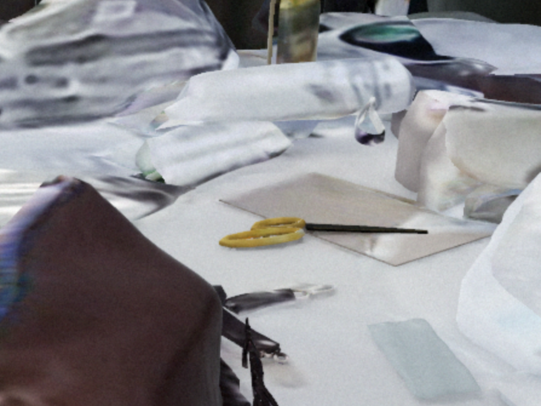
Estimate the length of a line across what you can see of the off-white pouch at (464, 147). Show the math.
Physical size: about 15.6 cm
Edges: (455, 217), (472, 97)
Apparent size = sqrt((472 - 455)^2 + (217 - 97)^2) = 121 px
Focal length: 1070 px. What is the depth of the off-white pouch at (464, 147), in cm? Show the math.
Distance from the camera = focal length * physical size / apparent size = 1070 * 15.6 / 121 = 138.0 cm
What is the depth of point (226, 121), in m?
1.559
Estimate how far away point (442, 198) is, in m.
1.378
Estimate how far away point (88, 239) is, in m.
0.918
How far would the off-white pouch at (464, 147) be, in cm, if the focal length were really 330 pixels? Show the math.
Distance from the camera = focal length * physical size / apparent size = 330 * 15.6 / 121 = 42.5 cm
